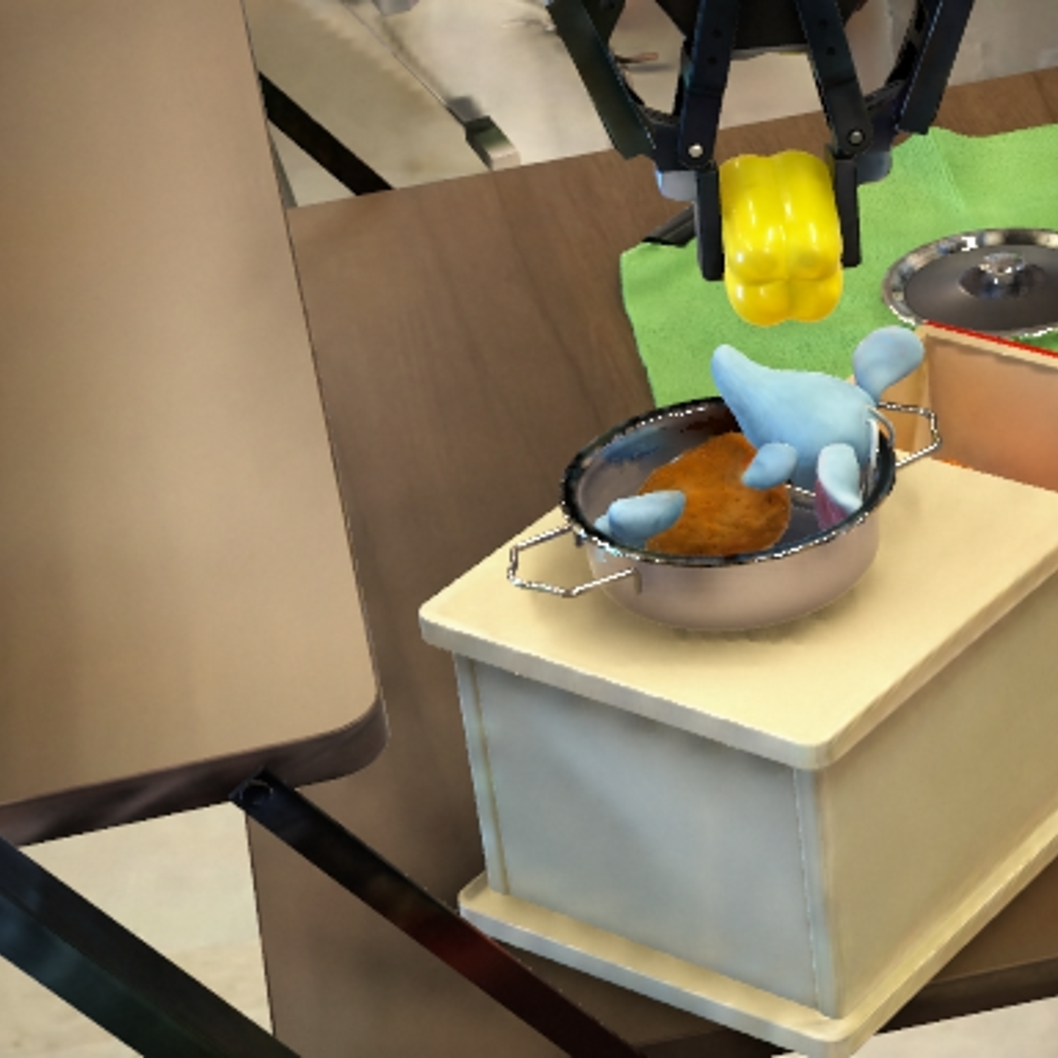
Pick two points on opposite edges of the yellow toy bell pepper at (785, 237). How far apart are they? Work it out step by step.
True size ≈ 3.8 cm
Opposite edges: (722, 242), (839, 234)
Size in pixels = √((839 − 722)² + (242 − 234)²) = 117 px
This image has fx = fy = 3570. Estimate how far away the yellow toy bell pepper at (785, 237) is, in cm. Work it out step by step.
Depth = focal length × true size / size in pixels = 3570 × 3.8 / 117 = 115.9 cm
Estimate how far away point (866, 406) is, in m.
1.046
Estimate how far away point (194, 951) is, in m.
2.312
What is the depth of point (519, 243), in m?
1.529
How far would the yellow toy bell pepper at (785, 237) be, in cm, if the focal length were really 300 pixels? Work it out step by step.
Depth = focal length × true size / size in pixels = 300 × 3.8 / 117 = 9.7 cm
